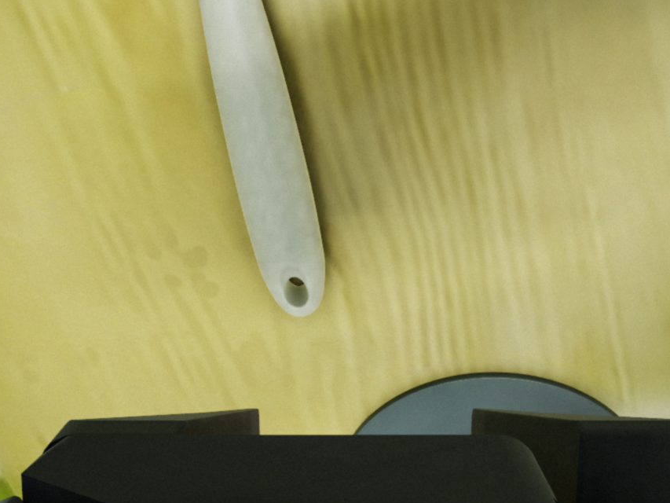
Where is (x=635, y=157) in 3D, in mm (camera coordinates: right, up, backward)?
(105, 33, -276)

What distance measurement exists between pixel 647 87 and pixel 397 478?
20.6cm

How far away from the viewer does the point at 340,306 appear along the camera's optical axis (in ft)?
1.05

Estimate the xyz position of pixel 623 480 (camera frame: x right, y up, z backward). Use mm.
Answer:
(42, -34, -115)

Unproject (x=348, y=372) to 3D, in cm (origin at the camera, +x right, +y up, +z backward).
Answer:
(0.6, -5.1, -33.4)

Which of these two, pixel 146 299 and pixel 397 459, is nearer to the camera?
pixel 397 459

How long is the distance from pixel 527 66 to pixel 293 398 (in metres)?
0.17

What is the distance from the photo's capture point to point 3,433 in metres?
0.37

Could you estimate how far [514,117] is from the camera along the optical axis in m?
0.27

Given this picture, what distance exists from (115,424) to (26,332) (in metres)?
0.25

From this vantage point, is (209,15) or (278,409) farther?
(278,409)

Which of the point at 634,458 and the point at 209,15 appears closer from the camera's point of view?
the point at 634,458

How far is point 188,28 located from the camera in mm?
272

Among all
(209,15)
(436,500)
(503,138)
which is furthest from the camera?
(503,138)

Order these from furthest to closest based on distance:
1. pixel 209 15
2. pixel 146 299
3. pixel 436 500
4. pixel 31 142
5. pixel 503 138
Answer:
pixel 146 299 → pixel 31 142 → pixel 503 138 → pixel 209 15 → pixel 436 500

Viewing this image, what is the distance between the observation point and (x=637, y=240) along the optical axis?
291mm

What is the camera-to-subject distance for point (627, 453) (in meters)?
0.11

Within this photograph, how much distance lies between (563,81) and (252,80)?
10.4 centimetres

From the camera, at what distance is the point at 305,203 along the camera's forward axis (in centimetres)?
27.8

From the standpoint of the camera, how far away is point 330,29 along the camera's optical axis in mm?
267

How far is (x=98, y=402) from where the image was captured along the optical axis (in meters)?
0.36

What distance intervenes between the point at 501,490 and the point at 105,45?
23.0 centimetres
